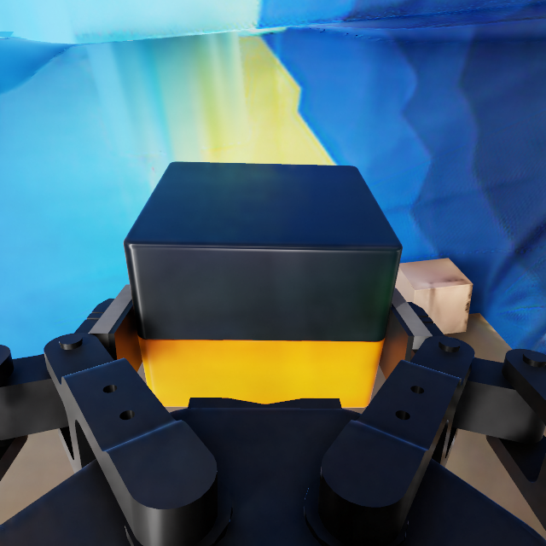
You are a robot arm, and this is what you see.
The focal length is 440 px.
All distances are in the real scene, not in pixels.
| Distance (the spot at pixel 296,2, the spot at pixel 61,457) | 323 millimeters |
| nearer of the spot at pixel 266,301 and the spot at pixel 61,457 | The spot at pixel 266,301 |
| how much farther the spot at pixel 296,2 is than the spot at pixel 136,422 | 161 millimeters |
| the spot at pixel 136,422 distance from the spot at pixel 193,344 | 61 millimeters |
